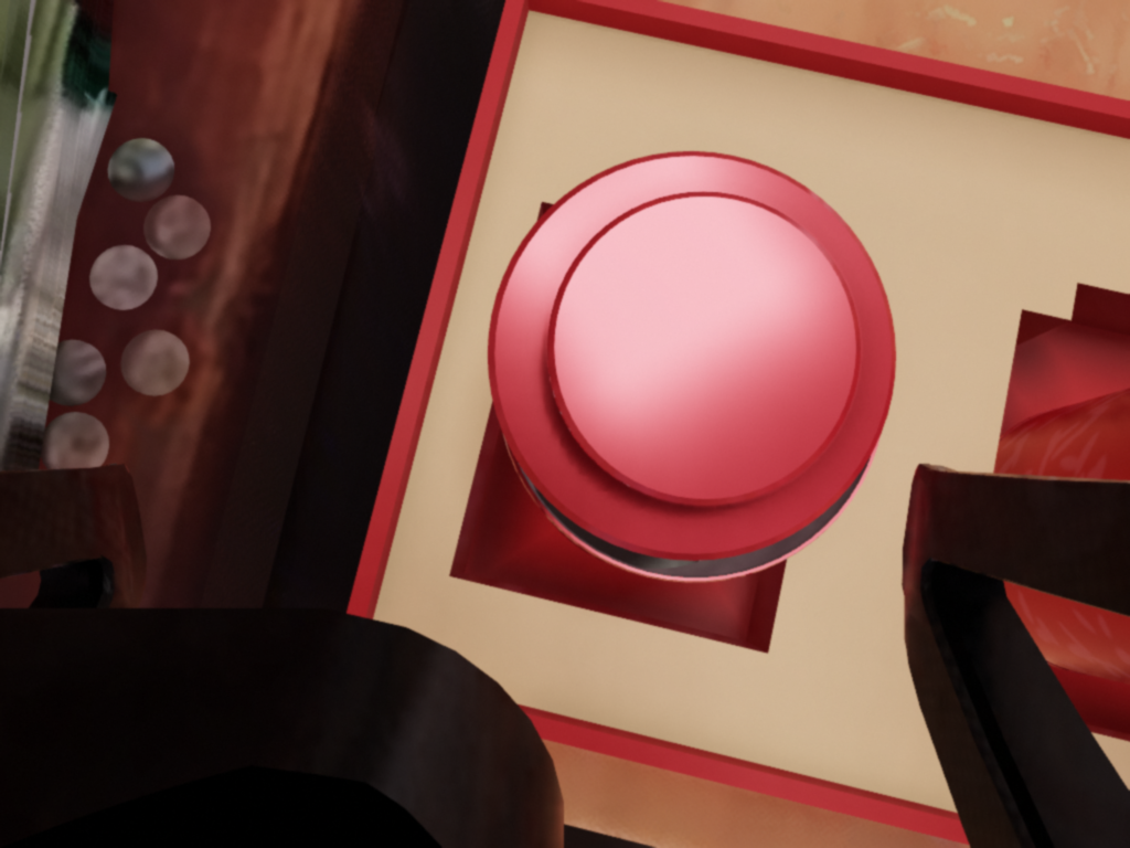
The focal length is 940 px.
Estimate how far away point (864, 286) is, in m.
0.219
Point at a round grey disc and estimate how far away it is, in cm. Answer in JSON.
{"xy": [124, 275], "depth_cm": 34.4}
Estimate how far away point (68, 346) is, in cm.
34.0
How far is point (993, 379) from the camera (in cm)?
30.6
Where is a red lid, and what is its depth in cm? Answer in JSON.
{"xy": [660, 382], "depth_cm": 20.2}
